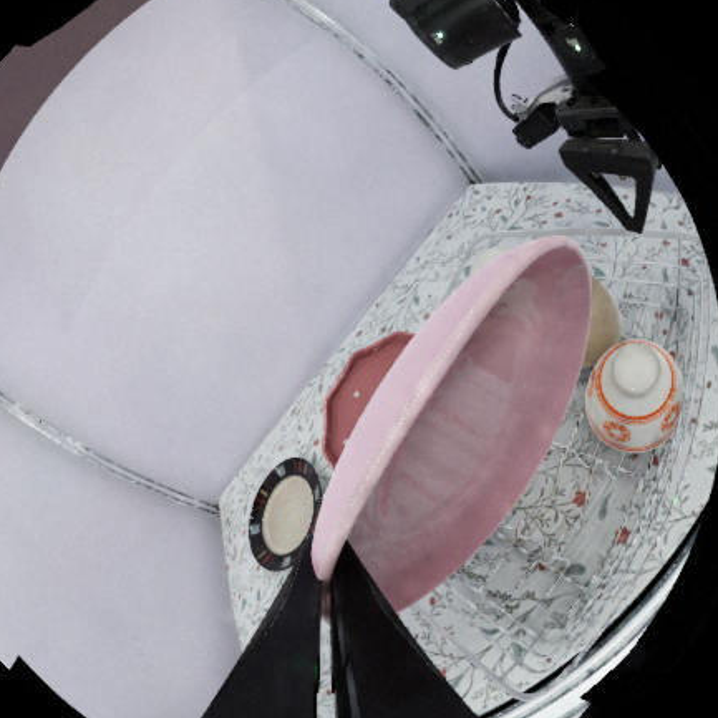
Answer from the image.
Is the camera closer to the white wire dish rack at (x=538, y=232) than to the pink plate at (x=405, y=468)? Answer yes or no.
no

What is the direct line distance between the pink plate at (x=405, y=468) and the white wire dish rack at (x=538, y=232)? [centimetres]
33.4 centimetres

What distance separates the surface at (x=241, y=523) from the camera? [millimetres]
626 millimetres

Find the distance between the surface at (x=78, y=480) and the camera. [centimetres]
49.0 centimetres

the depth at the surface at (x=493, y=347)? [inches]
5.1 inches

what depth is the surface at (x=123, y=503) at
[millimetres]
557 millimetres

